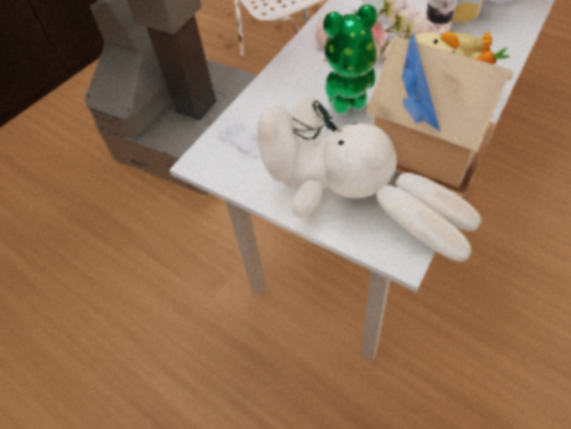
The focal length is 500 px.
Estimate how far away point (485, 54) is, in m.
1.17
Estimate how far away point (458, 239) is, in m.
0.94
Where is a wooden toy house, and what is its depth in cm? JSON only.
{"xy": [458, 106], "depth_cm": 94.0}
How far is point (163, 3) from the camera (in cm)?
145.9
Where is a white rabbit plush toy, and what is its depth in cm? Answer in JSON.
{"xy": [371, 154], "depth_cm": 95.2}
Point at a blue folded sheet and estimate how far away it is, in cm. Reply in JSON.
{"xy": [418, 110], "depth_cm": 96.4}
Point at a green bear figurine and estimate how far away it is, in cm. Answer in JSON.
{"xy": [349, 30], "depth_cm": 101.3}
